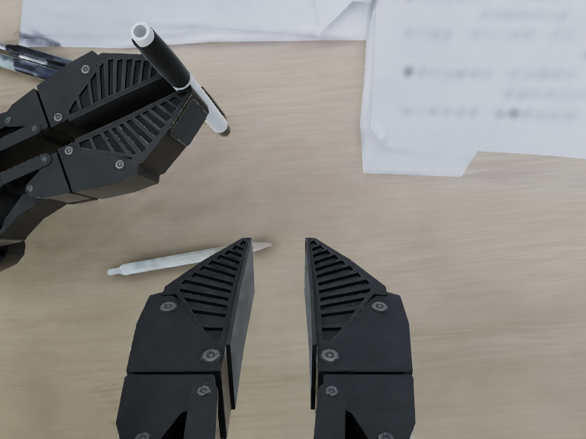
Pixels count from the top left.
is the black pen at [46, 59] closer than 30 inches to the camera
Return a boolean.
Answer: True
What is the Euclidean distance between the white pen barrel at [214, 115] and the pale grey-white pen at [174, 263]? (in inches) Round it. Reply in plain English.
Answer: I'd say 5 inches.
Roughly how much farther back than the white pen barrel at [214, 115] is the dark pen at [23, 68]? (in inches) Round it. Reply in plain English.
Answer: The dark pen at [23, 68] is 5 inches farther back.
